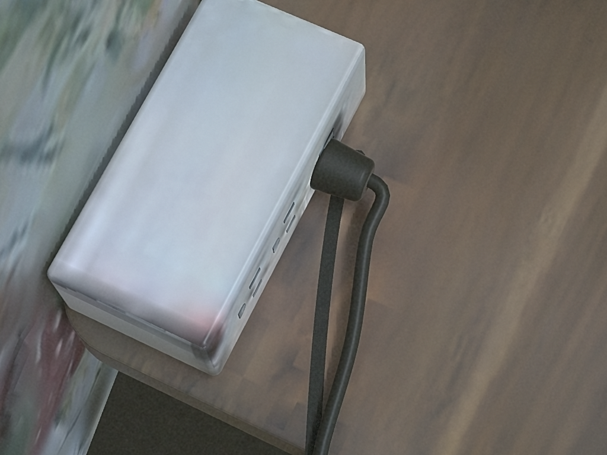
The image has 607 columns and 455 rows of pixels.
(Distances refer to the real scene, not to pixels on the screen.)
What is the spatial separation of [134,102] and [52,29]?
114 mm

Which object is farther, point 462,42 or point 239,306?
point 462,42

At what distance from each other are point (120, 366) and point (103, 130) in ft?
0.323

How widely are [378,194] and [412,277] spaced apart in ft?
0.125

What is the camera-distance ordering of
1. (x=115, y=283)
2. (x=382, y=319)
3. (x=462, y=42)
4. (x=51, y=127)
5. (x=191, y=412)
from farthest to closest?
(x=191, y=412) > (x=462, y=42) > (x=382, y=319) > (x=115, y=283) > (x=51, y=127)

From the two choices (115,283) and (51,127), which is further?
(115,283)

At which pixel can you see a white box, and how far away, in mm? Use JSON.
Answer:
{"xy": [188, 166], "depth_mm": 548}

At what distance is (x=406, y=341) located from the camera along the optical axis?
570mm

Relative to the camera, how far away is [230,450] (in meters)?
1.433

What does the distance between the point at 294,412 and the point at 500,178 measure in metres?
0.131

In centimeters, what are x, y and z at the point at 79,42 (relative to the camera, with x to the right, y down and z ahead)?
(-7.8, -6.5, 49.3)

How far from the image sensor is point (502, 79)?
1.993 ft

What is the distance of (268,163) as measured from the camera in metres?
0.546

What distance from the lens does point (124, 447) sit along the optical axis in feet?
4.714

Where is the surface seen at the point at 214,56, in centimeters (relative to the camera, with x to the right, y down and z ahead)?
(-3.5, -6.8, 56.3)

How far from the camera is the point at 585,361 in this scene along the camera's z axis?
1.857 ft

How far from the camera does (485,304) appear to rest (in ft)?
1.885

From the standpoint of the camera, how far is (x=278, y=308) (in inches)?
22.66
